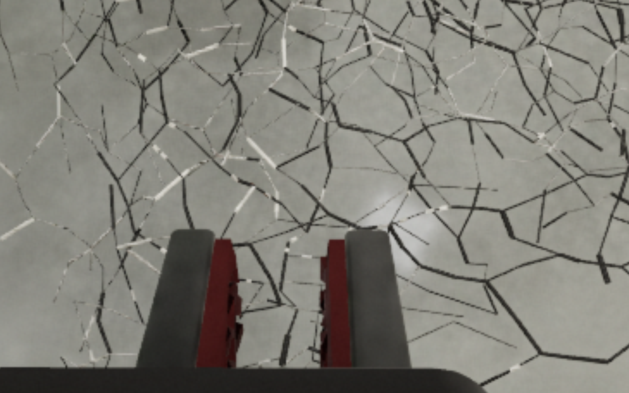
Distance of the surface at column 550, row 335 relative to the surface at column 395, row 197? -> 1.4 in
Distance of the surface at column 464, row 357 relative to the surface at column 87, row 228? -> 2.7 in
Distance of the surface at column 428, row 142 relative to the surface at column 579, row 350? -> 1.8 in
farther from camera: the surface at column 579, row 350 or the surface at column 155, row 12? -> the surface at column 155, row 12
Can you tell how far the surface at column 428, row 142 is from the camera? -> 7.0 in
